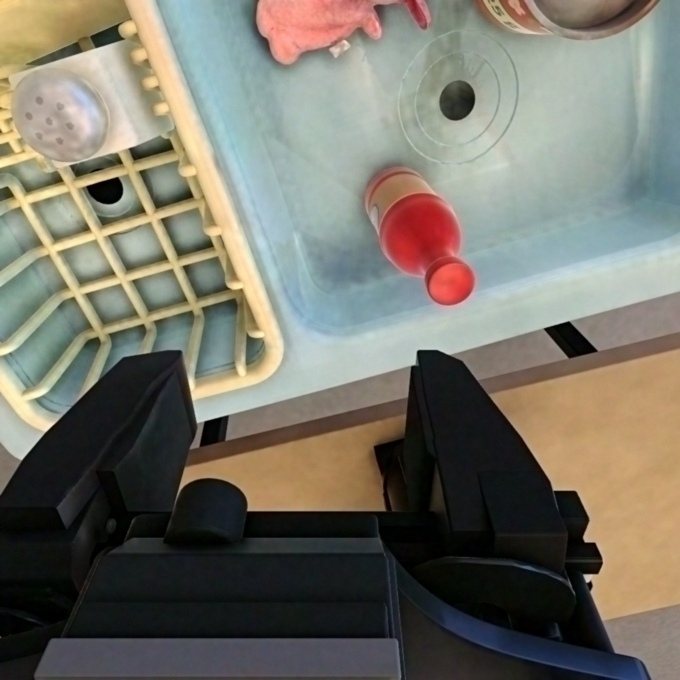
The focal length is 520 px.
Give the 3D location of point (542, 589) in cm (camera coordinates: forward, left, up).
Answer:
(7.2, -2.8, -3.5)

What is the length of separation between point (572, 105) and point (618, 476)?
365 mm

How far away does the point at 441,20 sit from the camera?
23.5 cm

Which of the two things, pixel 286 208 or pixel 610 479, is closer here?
pixel 286 208

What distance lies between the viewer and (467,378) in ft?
0.356

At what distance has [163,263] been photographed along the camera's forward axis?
272 millimetres

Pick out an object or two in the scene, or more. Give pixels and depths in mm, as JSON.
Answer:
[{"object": "yellow dish rack", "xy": [39, 18], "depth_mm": 182}]

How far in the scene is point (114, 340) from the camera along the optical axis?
0.986 feet

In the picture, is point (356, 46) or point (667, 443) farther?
point (667, 443)

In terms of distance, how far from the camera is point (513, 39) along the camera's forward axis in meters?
0.241

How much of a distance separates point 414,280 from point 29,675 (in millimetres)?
247

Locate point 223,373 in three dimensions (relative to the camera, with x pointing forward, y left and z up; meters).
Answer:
(0.251, 0.056, -0.016)

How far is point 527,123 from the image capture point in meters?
0.261

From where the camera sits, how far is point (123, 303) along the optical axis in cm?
28.9

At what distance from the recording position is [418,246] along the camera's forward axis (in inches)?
7.87

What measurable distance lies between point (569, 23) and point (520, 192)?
0.091 metres

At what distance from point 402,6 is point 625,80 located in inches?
4.61

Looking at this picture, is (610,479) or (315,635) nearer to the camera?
(315,635)
